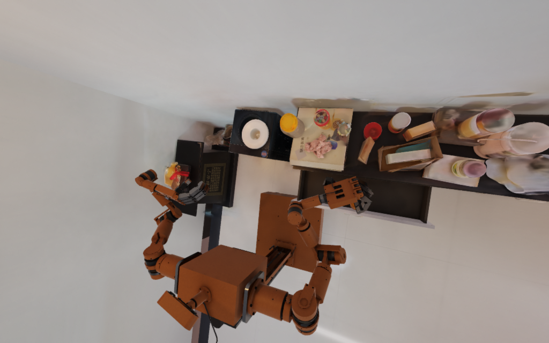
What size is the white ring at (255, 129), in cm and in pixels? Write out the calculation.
Real span ~ 17.6 cm
Edge pixels: (255, 119), (255, 148)
Span in pixels = 148 - 119 = 29 px
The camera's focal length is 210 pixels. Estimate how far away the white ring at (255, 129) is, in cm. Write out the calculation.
Depth = focal length * real span / span in pixels = 210 * 17.6 / 29 = 127.4 cm
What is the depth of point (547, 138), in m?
0.66
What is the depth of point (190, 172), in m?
1.85
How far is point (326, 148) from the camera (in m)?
1.07
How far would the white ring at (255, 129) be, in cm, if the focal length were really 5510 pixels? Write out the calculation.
Depth = focal length * real span / span in pixels = 5510 * 17.6 / 29 = 3344.0 cm
